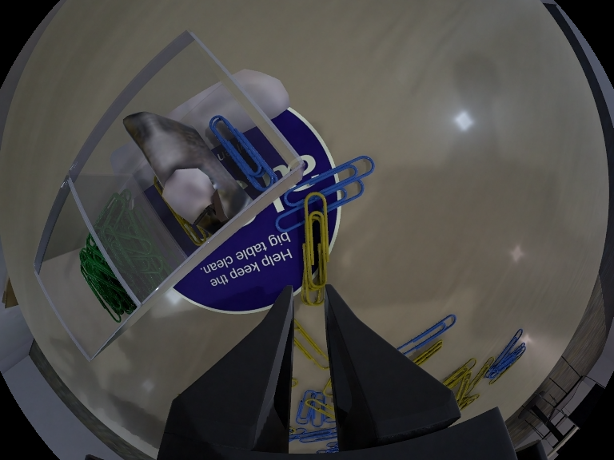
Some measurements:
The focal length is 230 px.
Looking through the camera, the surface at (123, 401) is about 15.4 cm away.
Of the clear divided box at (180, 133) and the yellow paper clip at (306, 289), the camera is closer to the clear divided box.
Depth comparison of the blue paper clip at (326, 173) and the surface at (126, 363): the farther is the surface at (126, 363).
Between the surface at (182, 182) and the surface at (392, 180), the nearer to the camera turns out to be the surface at (182, 182).
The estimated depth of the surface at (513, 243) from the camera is 12.3 cm.
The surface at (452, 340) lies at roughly 13.5 cm from the camera.
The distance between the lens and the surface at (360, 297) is 12.8 cm.
